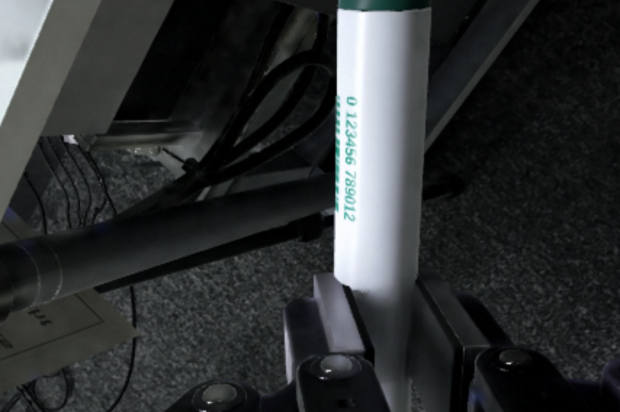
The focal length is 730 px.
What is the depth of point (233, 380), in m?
0.110
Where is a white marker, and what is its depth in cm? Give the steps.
Location: (365, 202)
Opposite edges: (335, 198), (421, 199)
Span in pixels = sqrt((421 - 335)^2 + (199 - 198)^2) = 86 px
Actual span: about 1.6 cm
Distance = focal length * actual span / span in pixels = 730 * 1.6 / 86 = 13.6 cm
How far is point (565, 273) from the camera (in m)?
0.887
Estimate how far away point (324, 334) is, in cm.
13.6
